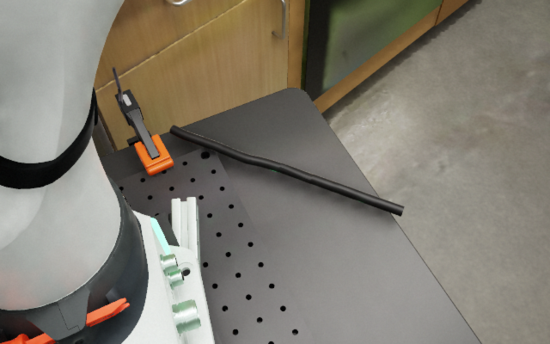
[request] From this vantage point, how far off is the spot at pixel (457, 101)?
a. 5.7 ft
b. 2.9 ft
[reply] a. 5.7 ft
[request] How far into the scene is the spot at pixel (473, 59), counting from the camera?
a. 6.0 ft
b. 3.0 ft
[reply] a. 6.0 ft
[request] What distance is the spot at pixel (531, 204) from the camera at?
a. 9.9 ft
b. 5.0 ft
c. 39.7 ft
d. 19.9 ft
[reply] b. 5.0 ft
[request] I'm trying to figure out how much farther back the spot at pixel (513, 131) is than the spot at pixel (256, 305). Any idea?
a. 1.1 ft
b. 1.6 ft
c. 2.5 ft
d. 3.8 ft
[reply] d. 3.8 ft
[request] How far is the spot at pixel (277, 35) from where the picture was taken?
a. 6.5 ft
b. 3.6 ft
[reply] b. 3.6 ft
